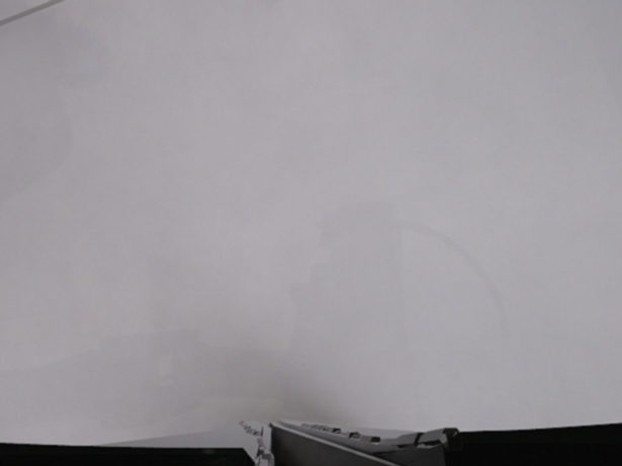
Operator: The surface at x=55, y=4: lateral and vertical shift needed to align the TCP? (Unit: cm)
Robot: left 7.8, up 6.8
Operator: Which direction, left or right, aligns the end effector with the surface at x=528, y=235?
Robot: right
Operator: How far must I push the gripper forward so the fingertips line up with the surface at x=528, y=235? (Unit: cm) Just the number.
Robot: 7.8
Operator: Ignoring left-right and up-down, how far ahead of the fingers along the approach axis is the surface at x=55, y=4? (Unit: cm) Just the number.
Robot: 14.8
